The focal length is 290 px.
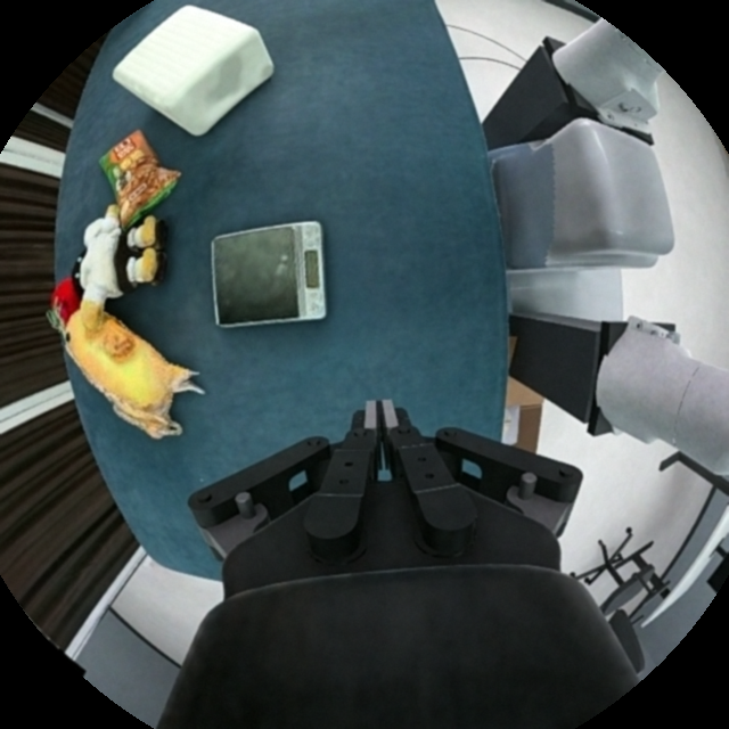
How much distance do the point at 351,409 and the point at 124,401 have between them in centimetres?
27.7

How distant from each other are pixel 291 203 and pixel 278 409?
241mm

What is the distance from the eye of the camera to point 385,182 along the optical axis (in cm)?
27.5

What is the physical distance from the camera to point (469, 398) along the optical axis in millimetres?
332

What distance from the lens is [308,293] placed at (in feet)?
0.953

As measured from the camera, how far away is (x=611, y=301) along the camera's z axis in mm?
638

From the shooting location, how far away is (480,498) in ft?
0.229

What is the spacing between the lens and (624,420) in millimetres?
280

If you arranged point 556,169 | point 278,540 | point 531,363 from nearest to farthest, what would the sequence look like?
point 278,540 → point 556,169 → point 531,363

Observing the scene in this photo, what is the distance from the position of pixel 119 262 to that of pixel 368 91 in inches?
14.63

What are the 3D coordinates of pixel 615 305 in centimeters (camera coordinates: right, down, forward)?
(76.7, -17.9, 63.9)

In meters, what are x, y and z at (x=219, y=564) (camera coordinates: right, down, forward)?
(-0.279, 0.385, 0.416)

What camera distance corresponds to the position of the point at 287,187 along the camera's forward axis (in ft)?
0.906

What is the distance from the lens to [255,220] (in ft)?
0.935

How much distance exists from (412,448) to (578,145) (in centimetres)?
46.7

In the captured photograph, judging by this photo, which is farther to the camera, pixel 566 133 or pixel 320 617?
pixel 566 133

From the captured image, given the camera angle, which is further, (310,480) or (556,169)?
(556,169)
